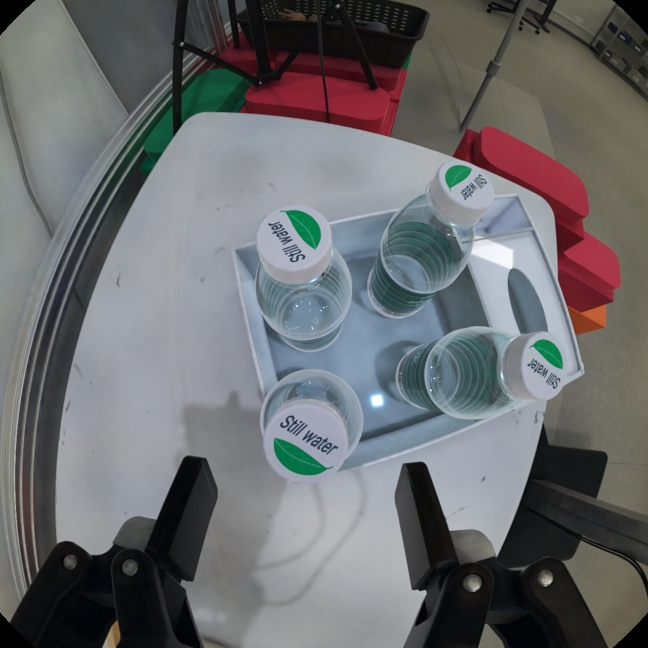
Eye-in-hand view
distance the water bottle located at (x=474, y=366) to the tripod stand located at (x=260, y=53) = 58.1 cm
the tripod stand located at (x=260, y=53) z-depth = 36.8 cm
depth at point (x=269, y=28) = 40.7 cm
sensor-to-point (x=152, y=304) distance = 31.0 cm
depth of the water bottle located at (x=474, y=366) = 14.4 cm
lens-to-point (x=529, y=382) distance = 10.6 cm
